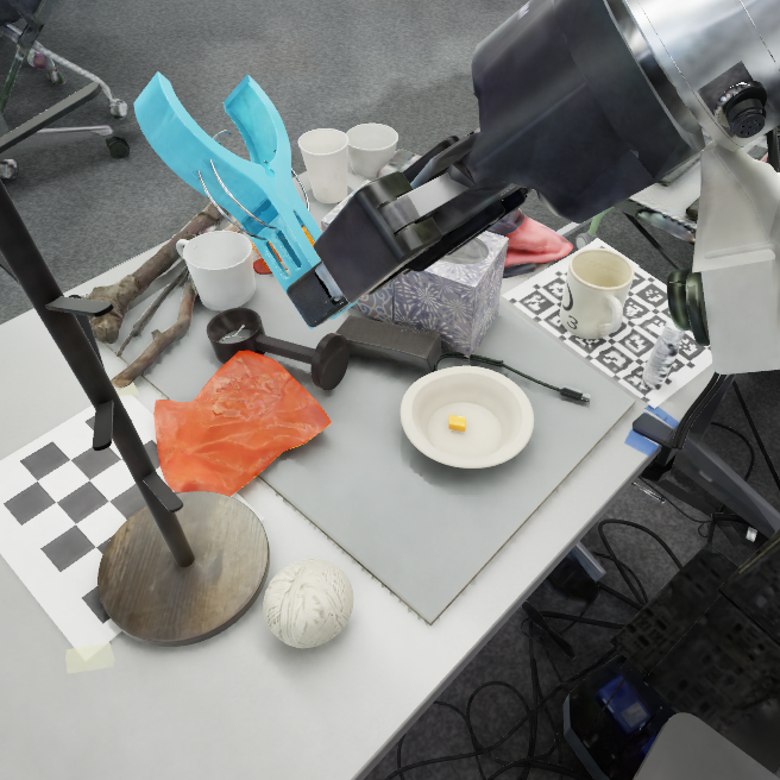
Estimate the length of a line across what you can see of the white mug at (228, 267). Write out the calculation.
True size ≈ 8.2 cm
Edge pixels: (192, 277), (253, 262)
Apparent size = √((253 - 192)² + (277 - 262)²) = 63 px
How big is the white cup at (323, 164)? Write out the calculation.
True size ≈ 11.6 cm
Edge pixels: (323, 128), (323, 203)
Apparent size = 203 - 128 = 75 px
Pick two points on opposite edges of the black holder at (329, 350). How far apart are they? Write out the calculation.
True size ≈ 19.4 cm
Edge pixels: (206, 328), (348, 365)
Apparent size = √((348 - 206)² + (365 - 328)²) = 147 px
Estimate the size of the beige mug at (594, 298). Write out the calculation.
True size ≈ 12.4 cm
Edge pixels: (587, 338), (605, 248)
Apparent size = √((605 - 587)² + (338 - 248)²) = 92 px
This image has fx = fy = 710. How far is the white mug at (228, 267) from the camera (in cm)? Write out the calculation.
Distance = focal length × true size / apparent size = 710 × 8.2 / 63 = 92.4 cm
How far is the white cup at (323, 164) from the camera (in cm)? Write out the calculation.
Distance = focal length × true size / apparent size = 710 × 11.6 / 75 = 109.8 cm
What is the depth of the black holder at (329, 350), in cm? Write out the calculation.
Distance = focal length × true size / apparent size = 710 × 19.4 / 147 = 93.7 cm
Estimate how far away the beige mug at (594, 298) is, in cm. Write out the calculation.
Distance = focal length × true size / apparent size = 710 × 12.4 / 92 = 95.7 cm
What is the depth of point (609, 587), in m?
1.528
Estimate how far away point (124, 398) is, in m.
0.890
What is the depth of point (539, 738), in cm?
135.2
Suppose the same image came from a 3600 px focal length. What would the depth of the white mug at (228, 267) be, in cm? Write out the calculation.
Distance = focal length × true size / apparent size = 3600 × 8.2 / 63 = 468.6 cm
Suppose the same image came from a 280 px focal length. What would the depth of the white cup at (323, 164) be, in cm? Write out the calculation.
Distance = focal length × true size / apparent size = 280 × 11.6 / 75 = 43.3 cm
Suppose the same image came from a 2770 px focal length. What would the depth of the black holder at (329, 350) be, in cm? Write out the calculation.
Distance = focal length × true size / apparent size = 2770 × 19.4 / 147 = 365.6 cm
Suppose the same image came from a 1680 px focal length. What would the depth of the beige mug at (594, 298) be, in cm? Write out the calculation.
Distance = focal length × true size / apparent size = 1680 × 12.4 / 92 = 226.4 cm
